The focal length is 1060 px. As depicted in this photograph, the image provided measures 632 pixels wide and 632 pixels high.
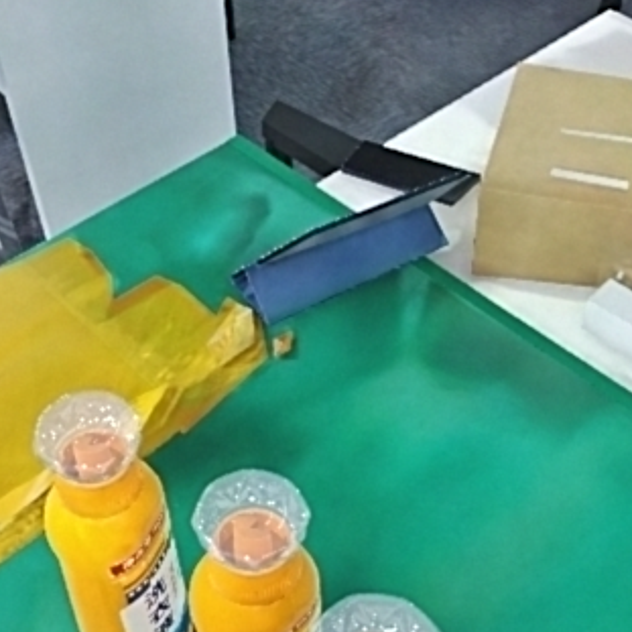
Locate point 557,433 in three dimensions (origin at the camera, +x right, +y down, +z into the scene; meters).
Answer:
(0.231, 0.113, 1.015)

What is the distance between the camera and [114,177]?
2280 millimetres

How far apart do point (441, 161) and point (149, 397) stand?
0.577 m

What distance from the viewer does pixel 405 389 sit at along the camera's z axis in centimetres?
105.5

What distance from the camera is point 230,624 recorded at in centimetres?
61.2

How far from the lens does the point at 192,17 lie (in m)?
2.203

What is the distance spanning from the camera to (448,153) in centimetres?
135.6

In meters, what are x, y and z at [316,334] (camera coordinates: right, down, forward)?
(0.000, 0.020, 1.110)

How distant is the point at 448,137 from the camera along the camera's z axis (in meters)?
1.380

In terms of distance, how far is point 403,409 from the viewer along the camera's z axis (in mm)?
1036

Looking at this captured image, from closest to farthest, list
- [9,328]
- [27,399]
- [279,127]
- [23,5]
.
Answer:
[27,399] < [9,328] < [279,127] < [23,5]

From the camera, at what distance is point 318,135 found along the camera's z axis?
4.824 ft

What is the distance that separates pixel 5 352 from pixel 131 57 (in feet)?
3.907

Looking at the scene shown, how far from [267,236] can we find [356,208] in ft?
0.407

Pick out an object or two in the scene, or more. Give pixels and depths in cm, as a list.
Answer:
- dark blue folded stand (352, 265): 116.1 cm
- brown cardboard box (612, 192): 111.3 cm
- orange bottle (110, 545): 65.7 cm

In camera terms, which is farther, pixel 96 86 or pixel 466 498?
pixel 96 86

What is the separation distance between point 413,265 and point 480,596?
421 mm

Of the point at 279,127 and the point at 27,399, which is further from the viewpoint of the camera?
the point at 279,127
